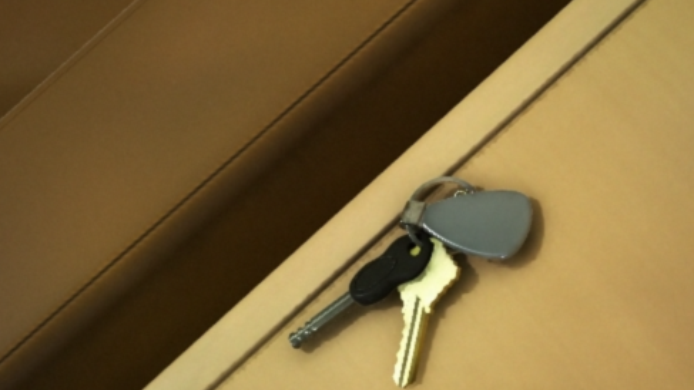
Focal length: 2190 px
**Question:** what depth is the keys @ (468, 227) at
Use centimeters. Number only.
**Answer:** 73.4

**Question:** closer one? the spot at (616, 362) / the spot at (12, 162)
**Answer:** spot at (616, 362)

**Question:** How long would a straight line from the spot at (86, 16) to the keys @ (468, 227) be, in centimeters? Number only.
**Answer:** 53.7

**Question:** quick q: the spot at (633, 96) farther from cam than the spot at (168, 161)?
**Answer:** no

